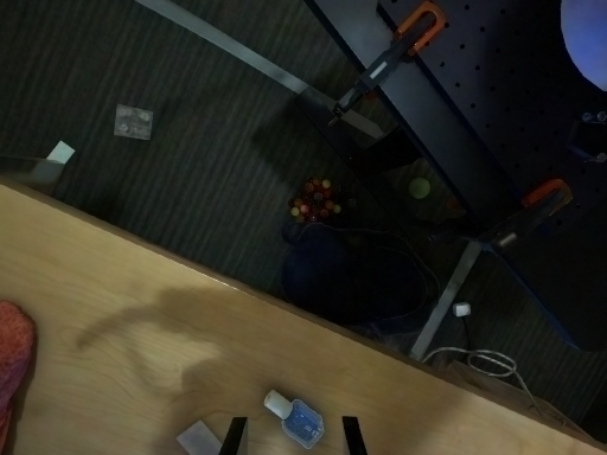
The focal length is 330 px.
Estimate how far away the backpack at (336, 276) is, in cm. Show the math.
Physical span ≈ 49.2 cm
Edges: (279, 275), (437, 279)
Span in pixels = sqrt((437 - 279)^2 + (279 - 275)^2) = 158 px
Distance from the camera = focal length * physical span / span in pixels = 330 * 49.2 / 158 = 102.8 cm
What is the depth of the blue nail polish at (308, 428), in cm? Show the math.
Physical span ≈ 4.1 cm
Edges: (290, 414), (320, 437)
Span in pixels = sqrt((320 - 290)^2 + (437 - 414)^2) = 38 px
Distance from the camera = focal length * physical span / span in pixels = 330 * 4.1 / 38 = 35.6 cm
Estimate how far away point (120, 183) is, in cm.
105.3
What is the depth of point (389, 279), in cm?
94.9
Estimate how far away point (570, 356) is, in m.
1.217
